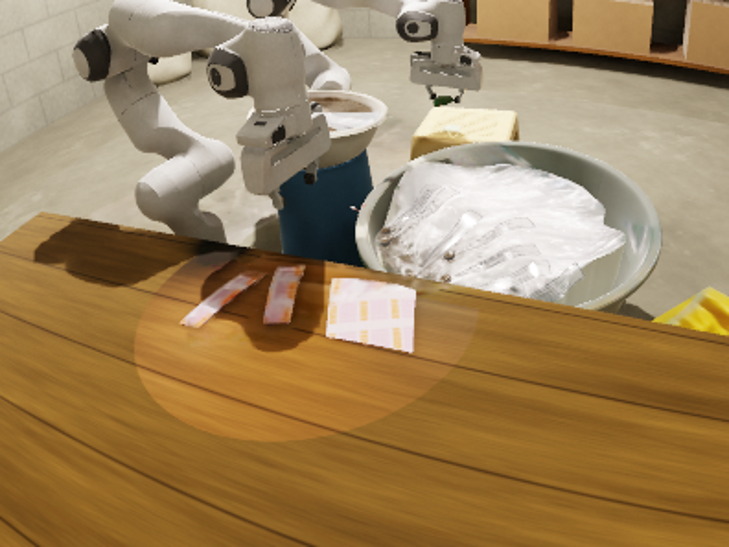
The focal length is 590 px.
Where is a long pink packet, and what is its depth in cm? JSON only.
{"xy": [280, 279], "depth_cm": 85.3}
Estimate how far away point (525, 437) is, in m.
0.614
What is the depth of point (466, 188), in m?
1.261
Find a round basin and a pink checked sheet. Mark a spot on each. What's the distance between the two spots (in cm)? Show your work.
Round basin: at (347, 150), depth ≈ 123.8 cm
Pink checked sheet: at (393, 310), depth ≈ 78.5 cm
Difference in the image plane ≈ 35.6 cm
Depth difference = 123.8 - 78.5 = 45.3 cm
Total distance = sqrt(difference in the image plane^2 + depth difference^2) = sqrt(35.6^2 + 45.3^2) = 57.6 cm
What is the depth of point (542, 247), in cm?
104.3
